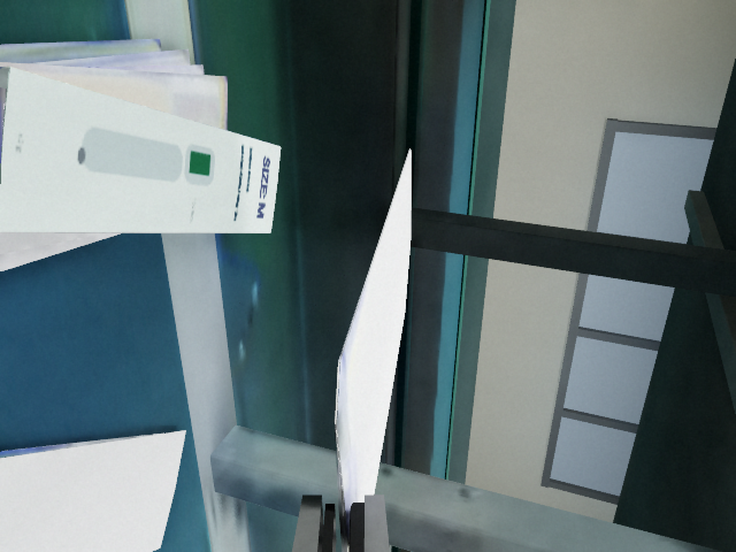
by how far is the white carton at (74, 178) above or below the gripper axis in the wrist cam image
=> 3.6 cm up
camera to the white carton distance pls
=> 21.0 cm
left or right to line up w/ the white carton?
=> left
